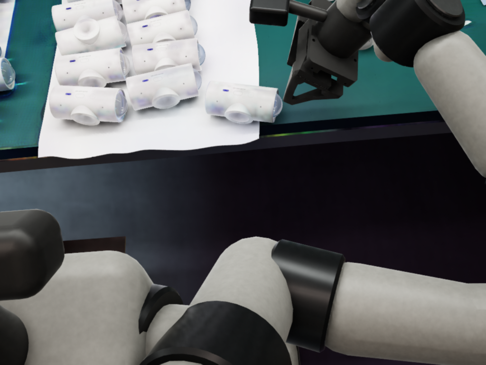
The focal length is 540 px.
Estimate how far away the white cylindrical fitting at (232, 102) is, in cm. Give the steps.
True size ≈ 10.6 cm
Opposite edges: (205, 99), (281, 108)
Apparent size = √((281 - 205)² + (108 - 99)²) = 77 px
Distance = focal length · true size / apparent size = 540 · 10.6 / 77 = 74.3 cm
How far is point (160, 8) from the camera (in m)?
0.838
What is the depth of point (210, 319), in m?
0.358
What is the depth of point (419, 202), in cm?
150.6
